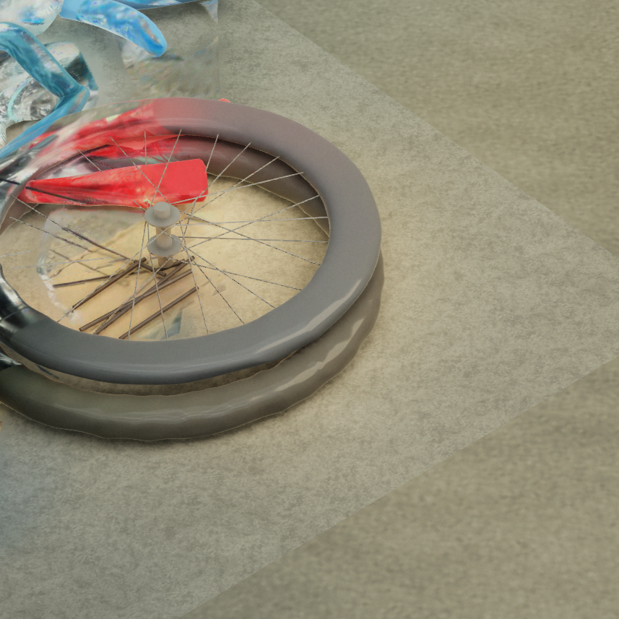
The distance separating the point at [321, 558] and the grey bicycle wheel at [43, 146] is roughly 95cm.
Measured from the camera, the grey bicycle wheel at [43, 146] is 417cm away.
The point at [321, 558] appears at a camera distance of 360cm.
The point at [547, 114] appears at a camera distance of 437cm.
